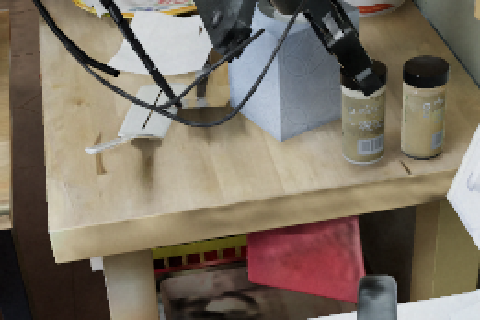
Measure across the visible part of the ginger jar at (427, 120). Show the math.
Actual size ≈ 4.5 cm
Edges: (403, 120), (444, 121)
Size in the image = sqrt((444 - 403)^2 + (121 - 120)^2) = 41 px
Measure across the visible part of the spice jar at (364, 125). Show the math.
Actual size ≈ 4.5 cm
Edges: (342, 125), (384, 125)
Size in the image = 384 - 342 = 42 px
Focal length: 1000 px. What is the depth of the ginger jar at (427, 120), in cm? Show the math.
Distance = focal length * actual size / size in the image = 1000 * 4.5 / 41 = 109.8 cm
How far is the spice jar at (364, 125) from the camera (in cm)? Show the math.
Distance = focal length * actual size / size in the image = 1000 * 4.5 / 42 = 107.1 cm
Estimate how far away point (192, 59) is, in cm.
132.5
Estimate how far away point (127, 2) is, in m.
1.485
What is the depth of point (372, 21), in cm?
139.7
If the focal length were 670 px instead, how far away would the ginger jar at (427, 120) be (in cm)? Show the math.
Distance = focal length * actual size / size in the image = 670 * 4.5 / 41 = 73.5 cm
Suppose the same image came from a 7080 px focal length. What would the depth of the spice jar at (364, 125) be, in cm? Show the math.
Distance = focal length * actual size / size in the image = 7080 * 4.5 / 42 = 758.6 cm
